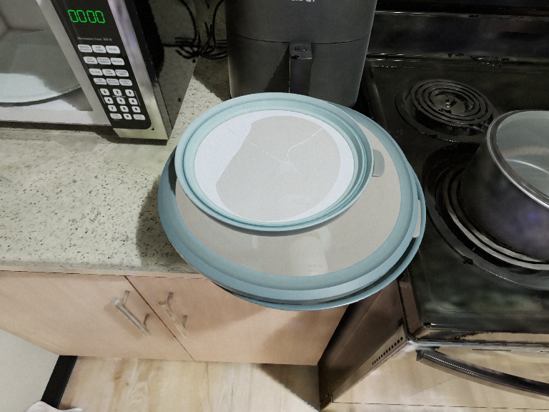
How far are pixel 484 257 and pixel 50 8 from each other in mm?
679

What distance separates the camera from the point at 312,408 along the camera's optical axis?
108.8cm

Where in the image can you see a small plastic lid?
(211,134)

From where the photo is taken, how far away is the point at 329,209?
333 mm

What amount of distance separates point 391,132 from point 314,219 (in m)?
0.324

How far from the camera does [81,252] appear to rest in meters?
0.467

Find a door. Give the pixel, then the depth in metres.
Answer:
(101, 317), 0.745 metres

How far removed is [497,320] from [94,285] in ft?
2.053

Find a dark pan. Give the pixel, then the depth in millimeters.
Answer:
(537, 223), 359 millimeters

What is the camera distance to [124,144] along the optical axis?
0.604 m

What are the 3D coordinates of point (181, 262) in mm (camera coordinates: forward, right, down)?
(462, -131, 80)

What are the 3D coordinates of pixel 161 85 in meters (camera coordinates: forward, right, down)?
(0.532, -0.183, -0.196)

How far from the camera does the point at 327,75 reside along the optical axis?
56.8 cm

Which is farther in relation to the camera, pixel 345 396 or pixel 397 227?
pixel 345 396

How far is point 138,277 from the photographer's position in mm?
563

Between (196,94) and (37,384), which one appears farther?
(37,384)

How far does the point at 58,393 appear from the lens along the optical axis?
1.091m

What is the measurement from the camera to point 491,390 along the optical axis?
636 mm

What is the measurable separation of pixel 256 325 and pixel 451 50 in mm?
736

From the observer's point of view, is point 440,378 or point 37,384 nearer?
point 440,378
